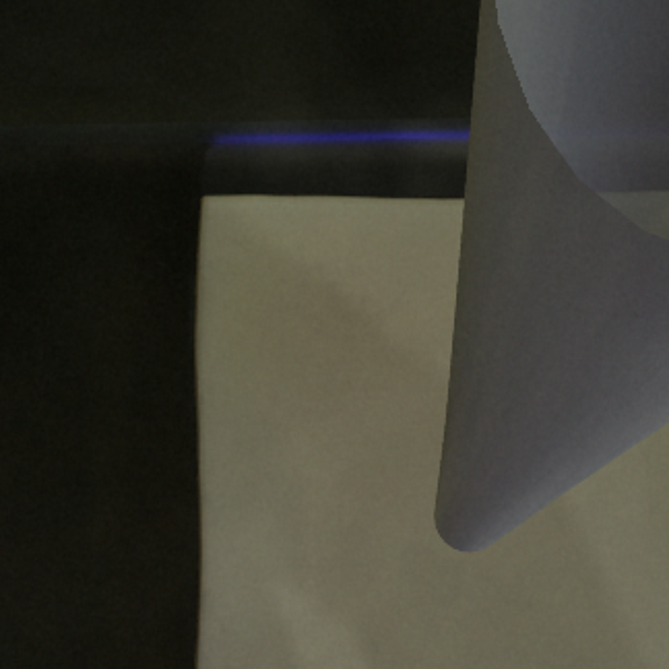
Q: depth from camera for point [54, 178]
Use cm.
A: Roughly 23 cm
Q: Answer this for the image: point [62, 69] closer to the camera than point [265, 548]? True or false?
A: False
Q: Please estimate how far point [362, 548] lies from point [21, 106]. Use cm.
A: Roughly 12 cm
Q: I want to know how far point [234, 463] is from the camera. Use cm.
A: Roughly 14 cm
